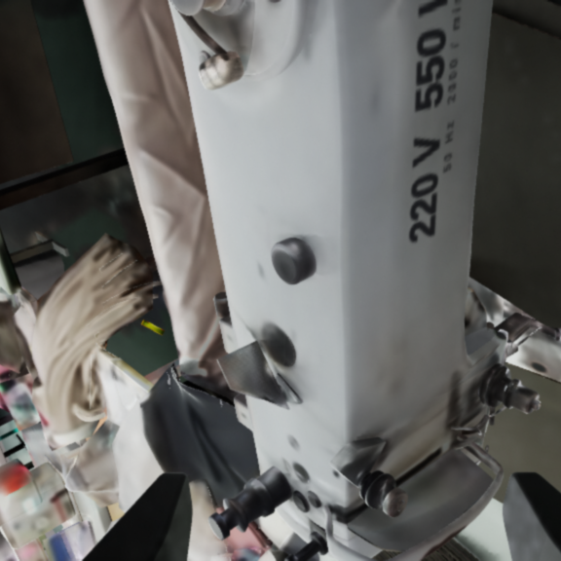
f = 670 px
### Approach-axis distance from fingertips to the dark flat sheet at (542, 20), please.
242 mm

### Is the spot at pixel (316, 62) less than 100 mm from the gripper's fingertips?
nope

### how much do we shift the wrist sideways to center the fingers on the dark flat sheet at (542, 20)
right 99 mm

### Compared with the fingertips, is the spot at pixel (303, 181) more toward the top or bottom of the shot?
top

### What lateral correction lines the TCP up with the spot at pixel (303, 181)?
left 8 mm

